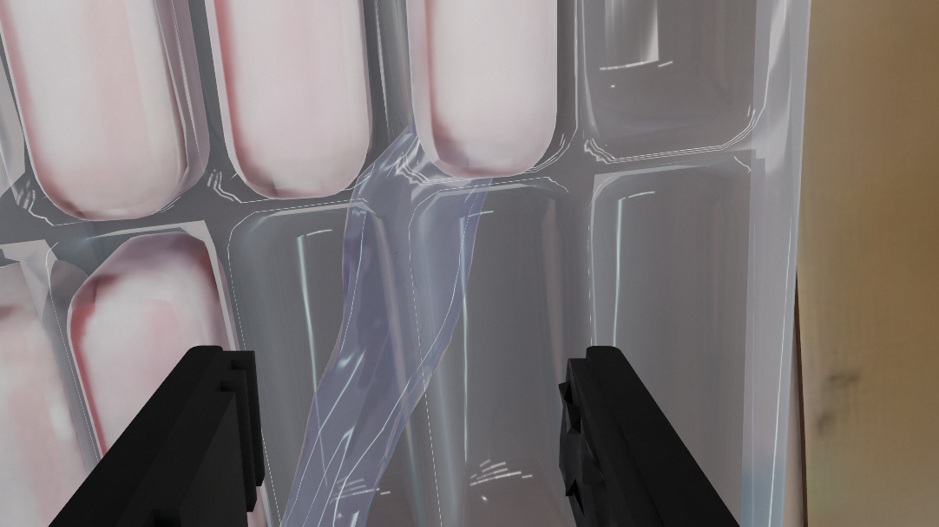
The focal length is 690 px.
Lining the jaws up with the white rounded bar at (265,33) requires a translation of 29 millimetres left and 37 millimetres up.
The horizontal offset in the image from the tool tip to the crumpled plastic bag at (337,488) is 20 millimetres left.
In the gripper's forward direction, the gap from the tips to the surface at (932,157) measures 112 millimetres.
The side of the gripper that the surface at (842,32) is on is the right.
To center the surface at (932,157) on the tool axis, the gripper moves 137 millimetres right and 3 millimetres up.
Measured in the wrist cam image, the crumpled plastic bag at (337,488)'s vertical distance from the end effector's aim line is 72 millimetres down.
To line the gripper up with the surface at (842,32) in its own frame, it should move 107 millimetres right and 35 millimetres up.
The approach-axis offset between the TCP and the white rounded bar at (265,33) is 71 millimetres.
